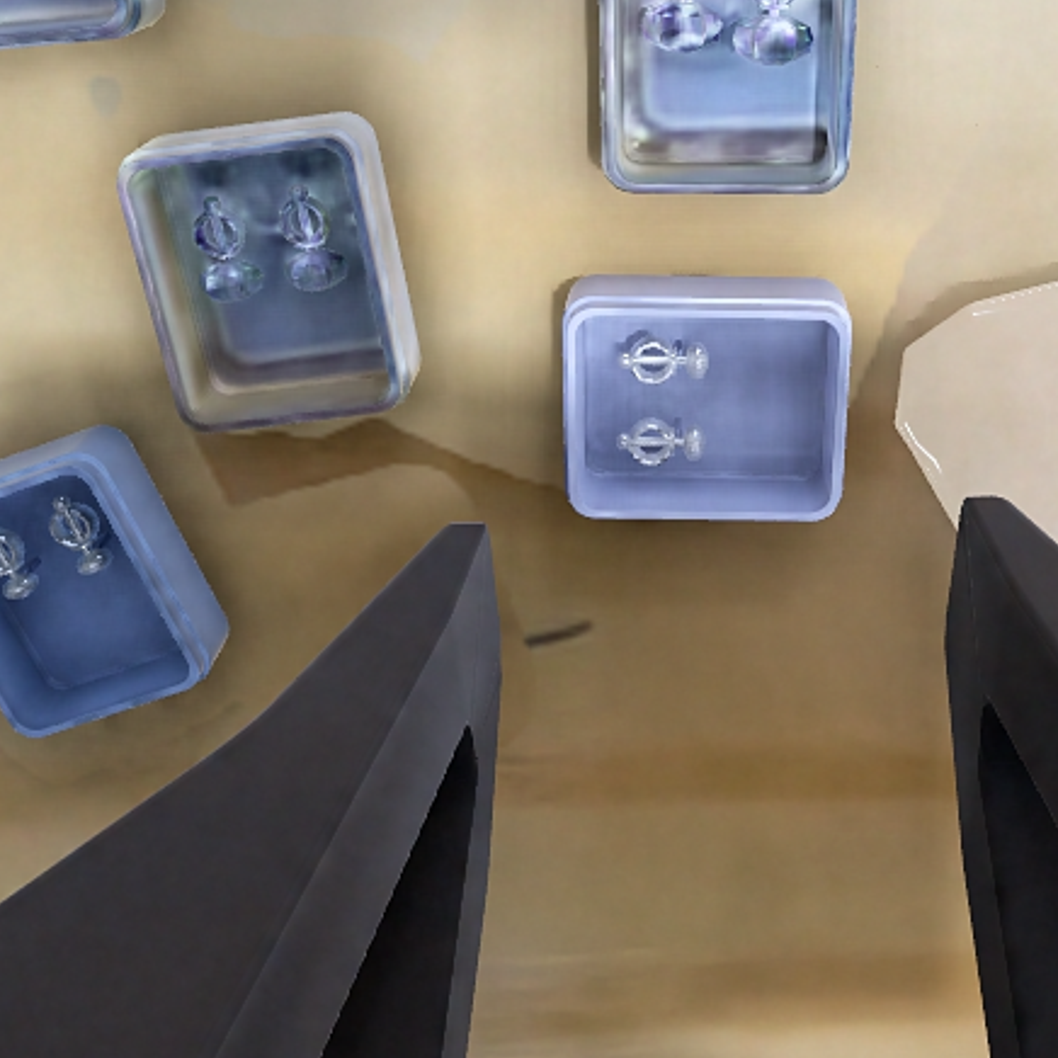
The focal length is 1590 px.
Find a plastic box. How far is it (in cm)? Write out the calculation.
Position in the image: (763, 362)
Edges: (563, 395), (846, 399)
Apparent size = √((846 - 563)² + (399 - 395)²) = 283 px
Real size ≈ 2.4 cm
Depth = focal length · real size / apparent size = 1590 · 2.4 / 283 = 13.5 cm
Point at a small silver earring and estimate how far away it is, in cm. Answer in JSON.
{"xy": [632, 360], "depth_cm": 14.0}
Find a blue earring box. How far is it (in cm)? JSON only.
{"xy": [88, 537], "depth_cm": 14.6}
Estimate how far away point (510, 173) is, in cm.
14.0
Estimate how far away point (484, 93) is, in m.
0.137
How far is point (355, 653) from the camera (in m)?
0.090
